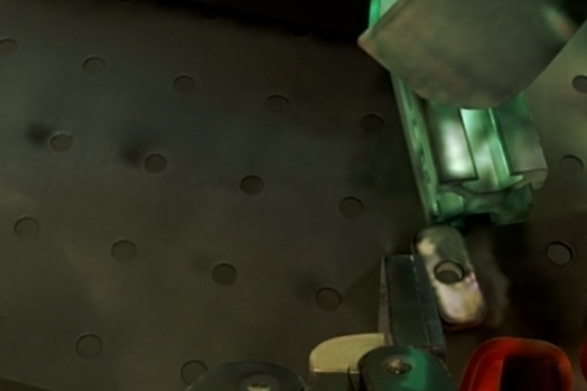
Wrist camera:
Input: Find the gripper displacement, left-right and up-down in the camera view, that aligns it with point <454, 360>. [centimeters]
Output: 0.0cm left, 3.2cm down
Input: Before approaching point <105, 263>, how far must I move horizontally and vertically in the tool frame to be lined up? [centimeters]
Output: 8.3cm left, 1.7cm down
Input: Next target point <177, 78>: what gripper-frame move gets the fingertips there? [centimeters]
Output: 7.0cm left, 1.9cm up, 9.8cm forward
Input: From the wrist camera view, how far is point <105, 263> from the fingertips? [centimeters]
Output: 10.1cm
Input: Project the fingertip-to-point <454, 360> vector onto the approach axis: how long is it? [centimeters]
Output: 3.9cm
